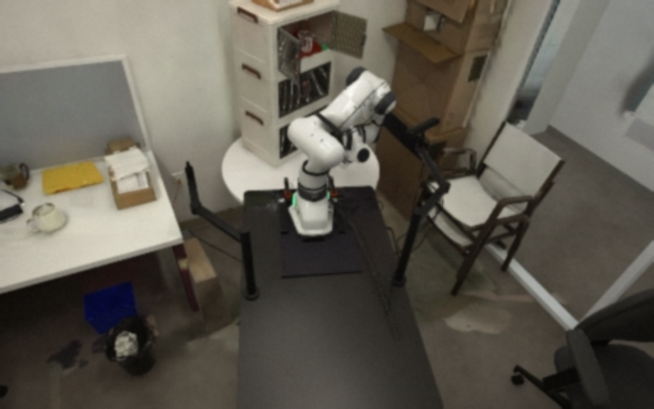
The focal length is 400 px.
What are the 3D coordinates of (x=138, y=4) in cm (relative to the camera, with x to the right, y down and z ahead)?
(-88.7, -94.1, 190.6)

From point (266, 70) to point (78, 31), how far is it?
0.873 m

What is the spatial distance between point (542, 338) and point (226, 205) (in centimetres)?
224.5

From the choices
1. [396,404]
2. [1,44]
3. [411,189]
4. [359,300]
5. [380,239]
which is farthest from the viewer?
[411,189]

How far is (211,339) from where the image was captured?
91.71 inches

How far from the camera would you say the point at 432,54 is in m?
2.274

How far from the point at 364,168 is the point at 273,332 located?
1.280 meters

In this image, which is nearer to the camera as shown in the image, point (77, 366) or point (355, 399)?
point (355, 399)

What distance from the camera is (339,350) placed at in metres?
1.301

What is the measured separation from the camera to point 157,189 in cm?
212.0

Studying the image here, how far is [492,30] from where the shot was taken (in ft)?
7.475

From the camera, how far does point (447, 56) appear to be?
88.62 inches

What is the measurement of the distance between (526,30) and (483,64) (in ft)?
0.934

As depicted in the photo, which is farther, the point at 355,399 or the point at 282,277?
the point at 282,277

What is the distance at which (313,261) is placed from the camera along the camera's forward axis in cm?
154.7

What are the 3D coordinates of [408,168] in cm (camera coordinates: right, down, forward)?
(58.7, -26.3, 292.8)

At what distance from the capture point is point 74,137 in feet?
6.956
